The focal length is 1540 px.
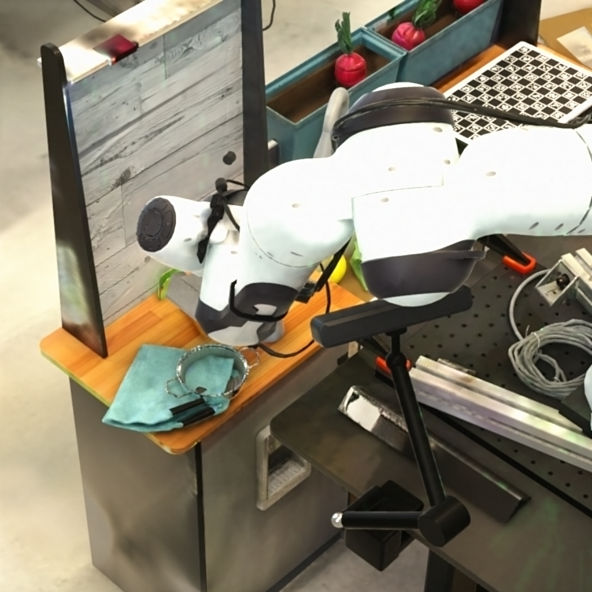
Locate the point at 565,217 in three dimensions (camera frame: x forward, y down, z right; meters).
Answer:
(1.472, -0.075, 0.259)

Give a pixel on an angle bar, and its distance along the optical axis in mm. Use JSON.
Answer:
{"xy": [481, 484], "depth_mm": 1810}

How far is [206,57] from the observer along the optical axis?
2097 mm

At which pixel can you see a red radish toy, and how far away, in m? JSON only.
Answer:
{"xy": [346, 71], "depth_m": 2.431}

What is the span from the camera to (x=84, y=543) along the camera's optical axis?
2654 millimetres

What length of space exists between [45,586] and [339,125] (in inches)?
53.17

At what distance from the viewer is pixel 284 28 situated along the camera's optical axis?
148.81 inches

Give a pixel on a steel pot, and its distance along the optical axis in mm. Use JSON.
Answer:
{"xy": [241, 367], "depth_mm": 2145}

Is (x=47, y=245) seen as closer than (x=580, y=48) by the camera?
Yes

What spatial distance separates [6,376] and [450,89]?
1.016 m

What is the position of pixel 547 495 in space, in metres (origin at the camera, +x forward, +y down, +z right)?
(1.822, 0.237, 0.298)

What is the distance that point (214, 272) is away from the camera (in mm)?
1837

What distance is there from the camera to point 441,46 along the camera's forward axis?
2534 millimetres

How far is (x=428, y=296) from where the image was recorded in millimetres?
1491

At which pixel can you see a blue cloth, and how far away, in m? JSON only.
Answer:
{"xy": [140, 403], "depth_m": 2.102}

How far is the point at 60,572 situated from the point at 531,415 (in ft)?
3.536

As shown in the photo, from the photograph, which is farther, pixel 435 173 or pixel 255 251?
pixel 255 251

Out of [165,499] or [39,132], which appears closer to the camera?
[165,499]

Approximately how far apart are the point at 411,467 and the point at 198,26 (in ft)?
2.161

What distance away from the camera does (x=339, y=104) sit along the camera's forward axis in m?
2.270

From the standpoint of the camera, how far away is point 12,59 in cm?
367.3
